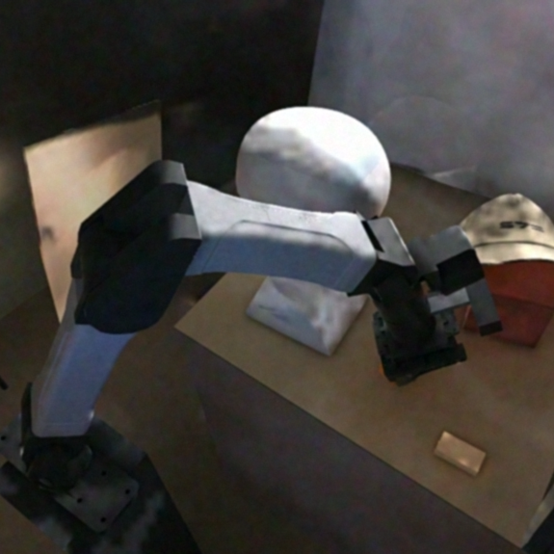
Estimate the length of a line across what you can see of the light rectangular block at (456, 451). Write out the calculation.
Real size ~ 5.8 cm
Opposite edges: (438, 442), (481, 465)
Size in pixels = sqrt((481 - 438)**2 + (465 - 442)**2) = 49 px
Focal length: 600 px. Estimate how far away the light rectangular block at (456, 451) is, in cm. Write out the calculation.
Depth = focal length * real size / size in pixels = 600 * 5.8 / 49 = 71.0 cm
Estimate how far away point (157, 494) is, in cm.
86.0
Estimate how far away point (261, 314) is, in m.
0.871
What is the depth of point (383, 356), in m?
0.743
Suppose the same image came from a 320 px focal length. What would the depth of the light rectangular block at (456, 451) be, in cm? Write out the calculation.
Depth = focal length * real size / size in pixels = 320 * 5.8 / 49 = 37.9 cm
